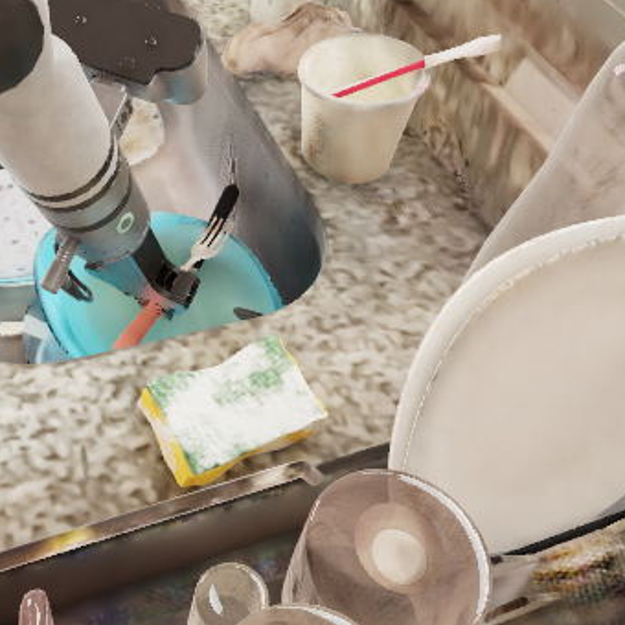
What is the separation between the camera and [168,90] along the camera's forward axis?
386 millimetres

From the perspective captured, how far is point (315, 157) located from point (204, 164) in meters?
0.229

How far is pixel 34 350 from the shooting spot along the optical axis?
1.835 ft

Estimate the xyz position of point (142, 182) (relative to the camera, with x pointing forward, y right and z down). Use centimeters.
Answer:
(75.8, -19.7, -14.8)

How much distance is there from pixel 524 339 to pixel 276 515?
14.4 cm

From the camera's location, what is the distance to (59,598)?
284 millimetres

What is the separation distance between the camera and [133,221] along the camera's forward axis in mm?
382

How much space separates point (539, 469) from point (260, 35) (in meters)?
0.480

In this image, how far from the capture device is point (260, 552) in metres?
0.334

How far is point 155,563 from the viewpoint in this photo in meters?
0.303

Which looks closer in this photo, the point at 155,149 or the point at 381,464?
the point at 381,464

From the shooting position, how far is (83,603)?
0.967ft

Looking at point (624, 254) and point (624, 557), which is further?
point (624, 557)

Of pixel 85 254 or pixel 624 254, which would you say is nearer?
pixel 624 254

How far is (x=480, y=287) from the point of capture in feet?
0.991

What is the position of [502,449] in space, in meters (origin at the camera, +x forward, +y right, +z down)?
(0.345, 0.094, 0.070)

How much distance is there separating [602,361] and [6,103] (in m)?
0.297

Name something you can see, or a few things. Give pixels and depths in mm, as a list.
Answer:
- white plate (556, 423): 354 mm
